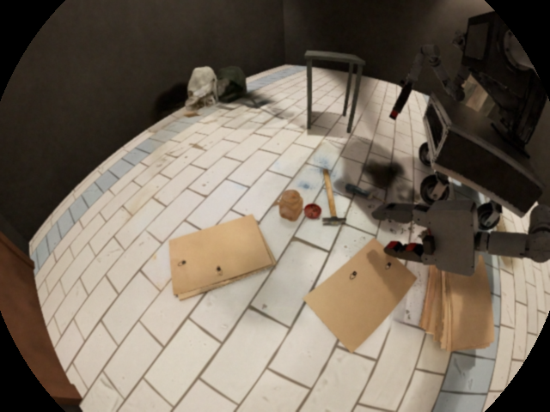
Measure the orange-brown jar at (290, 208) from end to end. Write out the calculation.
Real size ~ 10.7 cm
Edge pixels: (290, 189), (290, 221)
Size in the image = 221 - 189 = 32 px
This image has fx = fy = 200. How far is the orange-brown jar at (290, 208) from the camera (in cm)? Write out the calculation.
Distance from the camera = focal length * real size / size in the image = 200 * 10.7 / 32 = 66.9 cm
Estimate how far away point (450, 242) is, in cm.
32.0
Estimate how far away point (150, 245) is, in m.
0.66
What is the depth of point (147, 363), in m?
0.38
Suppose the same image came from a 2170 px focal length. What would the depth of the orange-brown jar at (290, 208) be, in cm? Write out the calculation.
Distance from the camera = focal length * real size / size in the image = 2170 * 10.7 / 32 = 725.6 cm
